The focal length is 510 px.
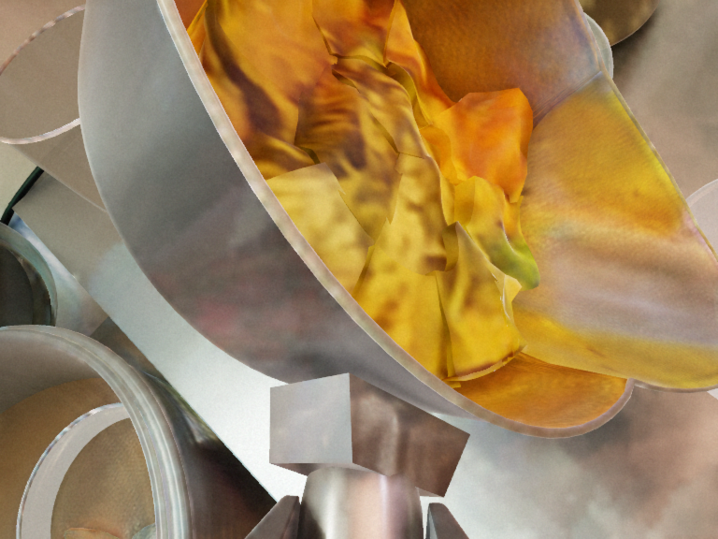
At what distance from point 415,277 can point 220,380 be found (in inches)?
10.93

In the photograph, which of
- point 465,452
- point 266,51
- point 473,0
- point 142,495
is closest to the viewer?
point 266,51

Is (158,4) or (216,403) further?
(216,403)

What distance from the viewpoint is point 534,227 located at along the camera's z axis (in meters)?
0.252

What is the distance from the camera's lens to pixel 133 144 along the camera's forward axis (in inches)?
4.00

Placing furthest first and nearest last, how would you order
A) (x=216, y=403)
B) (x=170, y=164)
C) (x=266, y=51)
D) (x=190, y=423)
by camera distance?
(x=190, y=423), (x=216, y=403), (x=266, y=51), (x=170, y=164)

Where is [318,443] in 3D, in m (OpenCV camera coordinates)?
(-0.008, 0.033, 0.098)

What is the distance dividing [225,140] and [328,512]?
0.066 metres

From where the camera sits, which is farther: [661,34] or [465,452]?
[661,34]

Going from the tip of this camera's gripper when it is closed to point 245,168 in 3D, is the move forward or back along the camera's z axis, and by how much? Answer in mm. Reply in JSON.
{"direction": "back", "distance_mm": 28}

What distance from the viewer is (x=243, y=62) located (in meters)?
0.167

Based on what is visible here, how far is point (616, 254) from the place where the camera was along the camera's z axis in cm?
25.0

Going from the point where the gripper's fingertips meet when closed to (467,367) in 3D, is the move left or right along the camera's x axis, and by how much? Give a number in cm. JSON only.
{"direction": "right", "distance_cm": 3.6}

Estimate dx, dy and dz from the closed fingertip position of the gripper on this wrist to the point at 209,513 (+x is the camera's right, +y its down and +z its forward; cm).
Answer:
(-11.0, 12.8, 27.5)

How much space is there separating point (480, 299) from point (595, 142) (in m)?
0.111

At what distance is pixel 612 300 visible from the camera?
241 mm

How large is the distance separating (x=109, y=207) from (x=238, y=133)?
4.6 centimetres

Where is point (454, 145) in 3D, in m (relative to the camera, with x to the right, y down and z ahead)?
(0.044, -0.057, 0.234)

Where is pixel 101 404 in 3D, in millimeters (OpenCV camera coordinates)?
(-265, 139, 527)

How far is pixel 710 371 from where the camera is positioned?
8.48 inches

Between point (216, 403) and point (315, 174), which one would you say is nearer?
point (315, 174)

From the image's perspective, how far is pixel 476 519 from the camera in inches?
11.99

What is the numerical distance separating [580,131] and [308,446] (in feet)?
0.675

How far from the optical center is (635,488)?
0.289 metres

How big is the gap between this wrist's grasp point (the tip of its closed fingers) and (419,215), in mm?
112

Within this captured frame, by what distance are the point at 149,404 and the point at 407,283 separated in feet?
0.965

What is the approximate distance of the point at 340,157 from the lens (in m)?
0.161
